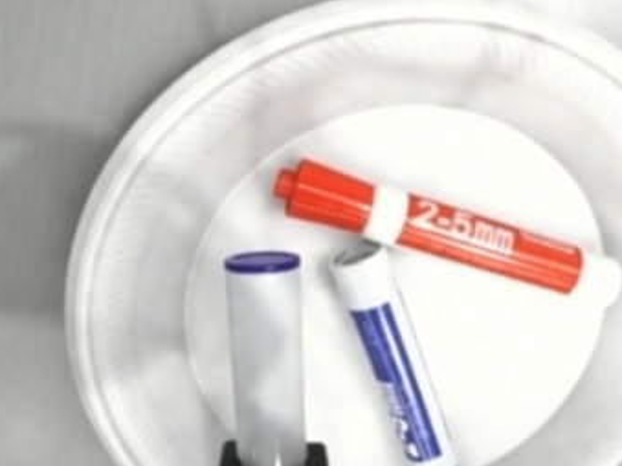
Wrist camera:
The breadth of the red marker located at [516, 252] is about 0.017 m.
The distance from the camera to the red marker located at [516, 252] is 0.169 m.
